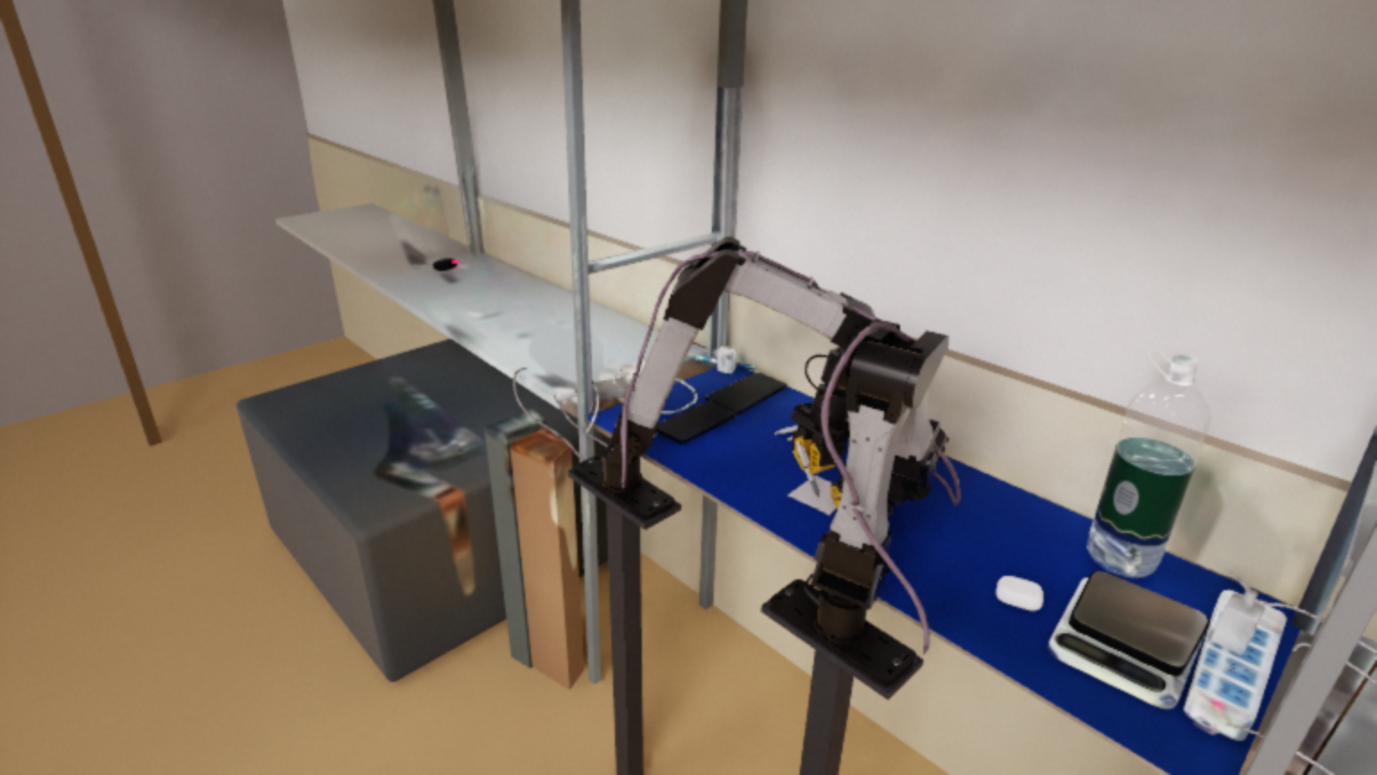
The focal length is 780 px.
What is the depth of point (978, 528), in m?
1.263
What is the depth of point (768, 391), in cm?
165.5
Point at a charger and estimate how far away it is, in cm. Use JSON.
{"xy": [1229, 632], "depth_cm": 97.0}
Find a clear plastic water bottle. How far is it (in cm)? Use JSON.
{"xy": [1166, 422], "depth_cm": 103.6}
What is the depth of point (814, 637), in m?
1.037
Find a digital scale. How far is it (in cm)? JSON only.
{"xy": [1105, 644], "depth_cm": 101.4}
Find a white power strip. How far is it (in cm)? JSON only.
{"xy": [1223, 687], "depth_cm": 92.6}
